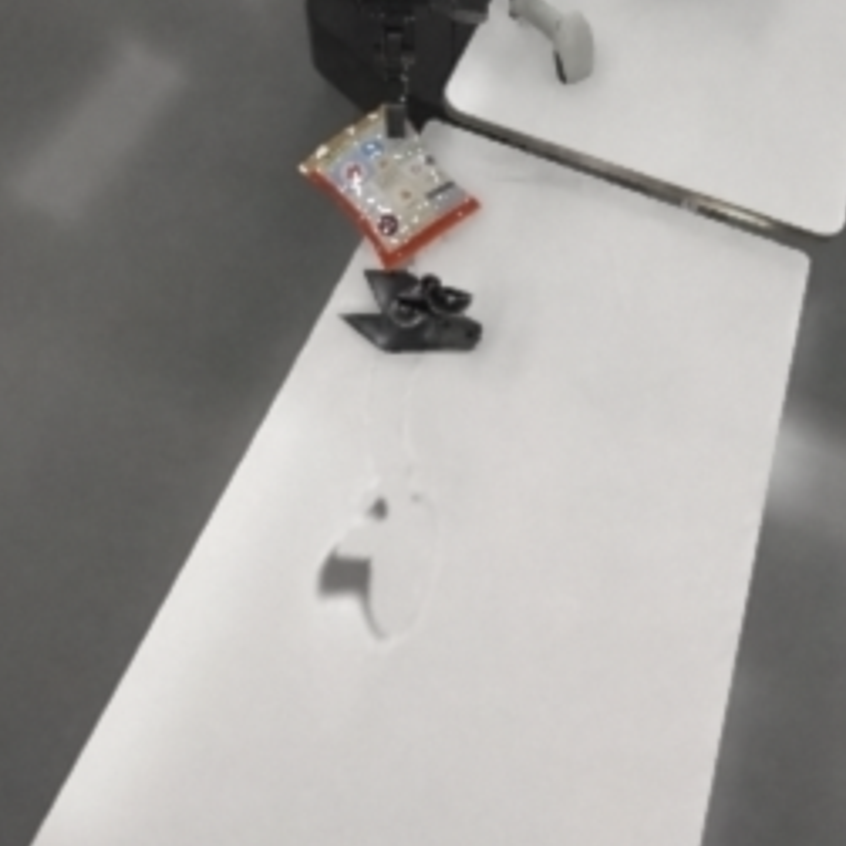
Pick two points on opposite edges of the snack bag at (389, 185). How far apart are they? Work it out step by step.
Real span ≈ 19.6 cm
Edge pixels: (342, 131), (435, 238)
Span in the image = √((435 − 342)² + (238 − 131)²) = 142 px
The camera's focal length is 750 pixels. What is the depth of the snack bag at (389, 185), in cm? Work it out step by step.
Distance = focal length × real span ÷ span in the image = 750 × 19.6 ÷ 142 = 103.5 cm
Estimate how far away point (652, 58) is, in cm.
117.3
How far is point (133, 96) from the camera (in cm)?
198.0
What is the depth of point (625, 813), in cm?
74.7
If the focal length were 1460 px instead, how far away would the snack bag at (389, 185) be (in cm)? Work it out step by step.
Distance = focal length × real span ÷ span in the image = 1460 × 19.6 ÷ 142 = 201.5 cm
